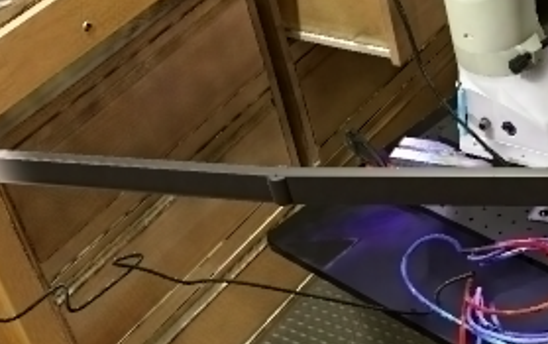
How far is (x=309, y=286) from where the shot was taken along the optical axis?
278.5 centimetres

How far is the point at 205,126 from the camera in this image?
2428 mm

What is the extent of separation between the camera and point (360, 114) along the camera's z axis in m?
2.804

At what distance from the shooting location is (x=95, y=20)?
2085 mm

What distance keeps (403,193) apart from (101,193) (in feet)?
3.785

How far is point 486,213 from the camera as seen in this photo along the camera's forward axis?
5.409 ft

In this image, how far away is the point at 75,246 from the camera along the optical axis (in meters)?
2.237

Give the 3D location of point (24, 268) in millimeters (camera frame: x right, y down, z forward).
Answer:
(-390, 151, 2081)

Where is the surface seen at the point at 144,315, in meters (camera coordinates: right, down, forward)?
(-0.236, 0.262, 2.406)

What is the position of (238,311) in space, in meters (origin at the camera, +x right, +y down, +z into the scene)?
(-0.070, 0.280, 2.621)

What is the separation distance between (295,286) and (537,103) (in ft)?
4.075

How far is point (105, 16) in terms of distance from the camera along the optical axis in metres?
2.098

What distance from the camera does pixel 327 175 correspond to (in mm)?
1195

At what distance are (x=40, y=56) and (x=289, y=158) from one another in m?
0.756

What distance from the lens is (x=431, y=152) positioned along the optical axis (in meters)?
1.725
